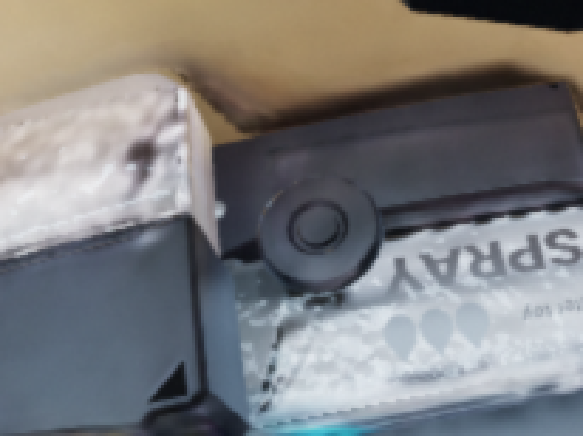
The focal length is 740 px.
<question>Depth estimate for the spot at (420, 117), please. In cm, please. Number only.</question>
<answer>12.8</answer>
<question>how far away is the spot at (216, 86) from the camera in this shot
In cm, please. Number only.</question>
<answer>11.9</answer>
<question>From this vantage point, how far off is the spot at (290, 417) in cm? Number only.</question>
<answer>10.9</answer>
<question>I'd like to know which is nearer the camera: the spot at (66, 403) or the spot at (360, 159).</question>
<answer>spot at (66, 403)</answer>
<question>Estimate how far from the lens the spot at (151, 94) is. In cm, please. Number only.</question>
<answer>11.1</answer>
<question>Say the depth of the spot at (165, 310). In cm, please. Number only.</question>
<answer>9.2</answer>
